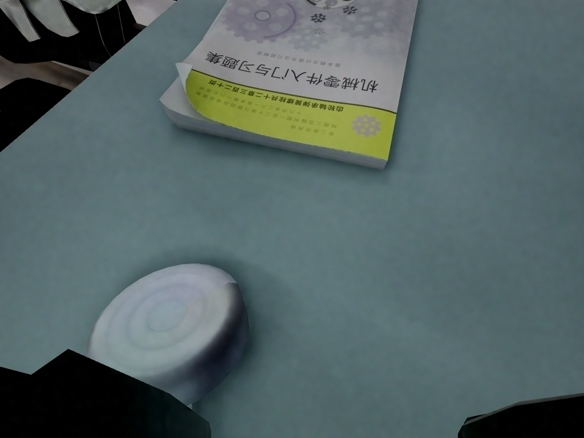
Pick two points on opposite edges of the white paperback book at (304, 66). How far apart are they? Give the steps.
Real size ≈ 18.6 cm
Edge pixels: (196, 46), (401, 85)
Size in pixels = √((401 − 196)² + (85 − 46)²) = 209 px
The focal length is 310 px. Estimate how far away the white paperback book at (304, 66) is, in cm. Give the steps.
Depth = focal length × real size ÷ size in pixels = 310 × 18.6 ÷ 209 = 27.6 cm
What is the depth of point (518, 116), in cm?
26.0
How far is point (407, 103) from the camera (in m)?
0.271
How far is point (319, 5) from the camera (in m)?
0.311
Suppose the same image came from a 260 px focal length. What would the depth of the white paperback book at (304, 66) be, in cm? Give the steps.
Depth = focal length × real size ÷ size in pixels = 260 × 18.6 ÷ 209 = 23.1 cm
